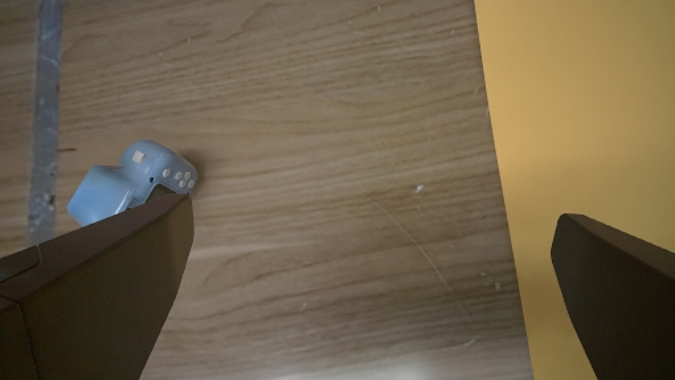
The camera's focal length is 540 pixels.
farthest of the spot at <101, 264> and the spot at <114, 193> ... The spot at <114, 193>
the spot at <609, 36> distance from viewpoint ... 34.1 cm
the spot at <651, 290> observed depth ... 7.9 cm
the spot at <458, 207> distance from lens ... 32.6 cm
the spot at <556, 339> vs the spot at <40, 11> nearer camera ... The spot at <556, 339>
